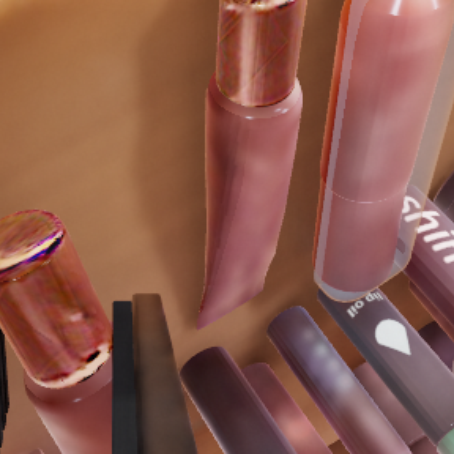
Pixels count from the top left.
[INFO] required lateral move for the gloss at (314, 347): right
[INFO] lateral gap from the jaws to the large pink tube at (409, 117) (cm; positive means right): 7
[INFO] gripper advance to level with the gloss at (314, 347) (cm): 11
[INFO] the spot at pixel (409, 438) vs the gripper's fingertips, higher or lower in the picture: lower
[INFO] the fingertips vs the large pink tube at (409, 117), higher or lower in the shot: lower
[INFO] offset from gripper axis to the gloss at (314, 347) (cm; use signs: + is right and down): [7, 7]
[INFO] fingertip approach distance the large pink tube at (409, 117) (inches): 2
